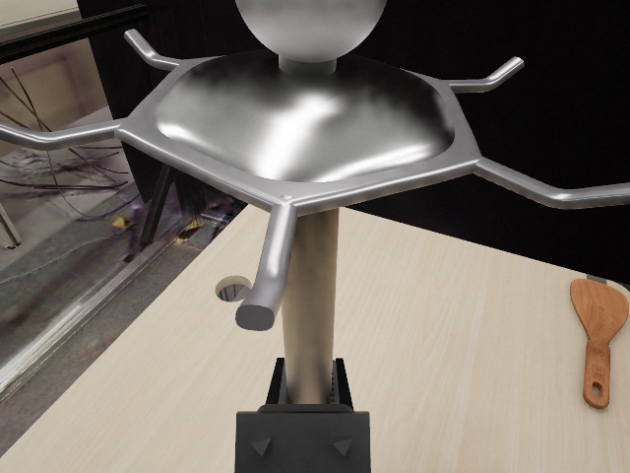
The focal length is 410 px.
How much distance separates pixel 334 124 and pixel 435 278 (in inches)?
22.18

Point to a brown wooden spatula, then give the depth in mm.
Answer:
(601, 315), 553 mm

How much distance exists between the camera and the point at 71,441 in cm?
41.9

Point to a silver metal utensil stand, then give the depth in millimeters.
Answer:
[314,137], 77 millimeters

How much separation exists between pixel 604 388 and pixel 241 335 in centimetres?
42.5

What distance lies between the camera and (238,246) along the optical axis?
2.141 feet

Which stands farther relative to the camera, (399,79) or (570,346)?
(570,346)

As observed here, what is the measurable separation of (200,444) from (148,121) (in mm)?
415

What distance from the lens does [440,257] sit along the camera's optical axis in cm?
64.4

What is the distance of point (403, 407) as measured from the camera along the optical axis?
455mm

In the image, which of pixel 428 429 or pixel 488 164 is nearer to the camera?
pixel 488 164

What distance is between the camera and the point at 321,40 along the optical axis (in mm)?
78

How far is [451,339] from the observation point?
1.726 ft

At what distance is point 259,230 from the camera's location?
0.686 meters

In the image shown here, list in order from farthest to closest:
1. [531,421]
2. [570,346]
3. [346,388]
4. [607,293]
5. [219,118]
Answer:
[607,293] > [570,346] > [531,421] > [346,388] > [219,118]

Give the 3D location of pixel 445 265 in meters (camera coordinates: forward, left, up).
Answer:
(0.630, -0.198, -0.044)

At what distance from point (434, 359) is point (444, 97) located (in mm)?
452

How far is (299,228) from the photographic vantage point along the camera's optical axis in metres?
0.112

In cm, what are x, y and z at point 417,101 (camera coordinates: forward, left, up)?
(9.2, -2.3, 3.0)
